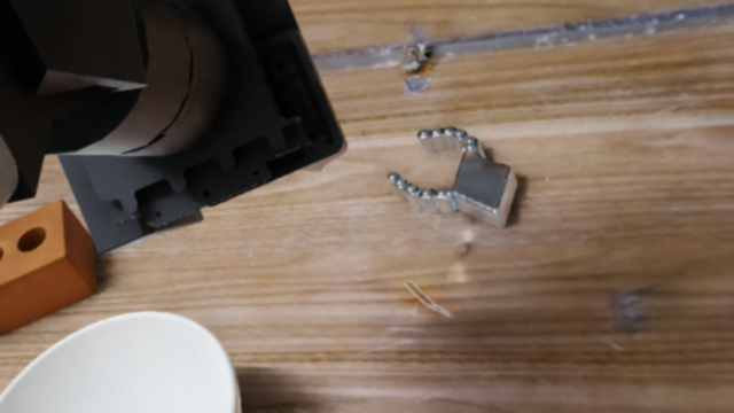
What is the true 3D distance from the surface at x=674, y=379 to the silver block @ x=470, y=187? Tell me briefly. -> Somewhere around 161 mm.
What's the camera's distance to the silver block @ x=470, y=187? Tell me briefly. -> Around 630 mm.
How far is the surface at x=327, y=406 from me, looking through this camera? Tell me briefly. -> I'd estimate 582 mm.
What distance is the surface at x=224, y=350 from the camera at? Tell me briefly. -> The surface at x=224, y=350 sits about 543 mm away.
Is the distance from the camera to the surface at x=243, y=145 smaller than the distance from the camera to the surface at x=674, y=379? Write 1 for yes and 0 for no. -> 1
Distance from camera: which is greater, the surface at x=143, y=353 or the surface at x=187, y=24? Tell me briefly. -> The surface at x=143, y=353 is further away.
